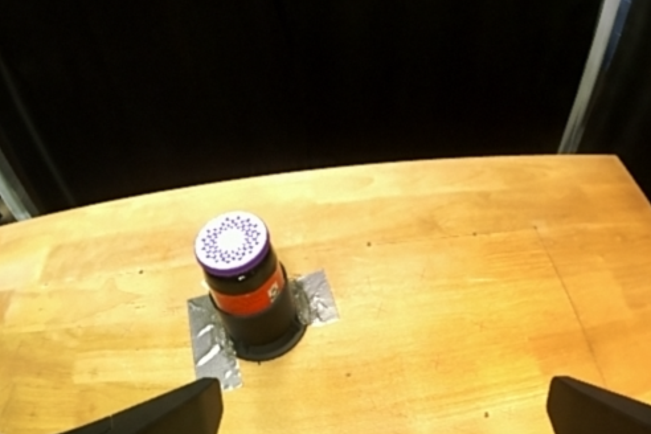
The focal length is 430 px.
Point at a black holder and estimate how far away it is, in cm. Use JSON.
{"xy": [274, 335], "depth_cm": 43.1}
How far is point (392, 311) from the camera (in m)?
0.469
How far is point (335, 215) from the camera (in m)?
0.553
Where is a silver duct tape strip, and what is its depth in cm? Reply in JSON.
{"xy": [310, 299], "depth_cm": 47.9}
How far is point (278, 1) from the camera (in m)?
0.663
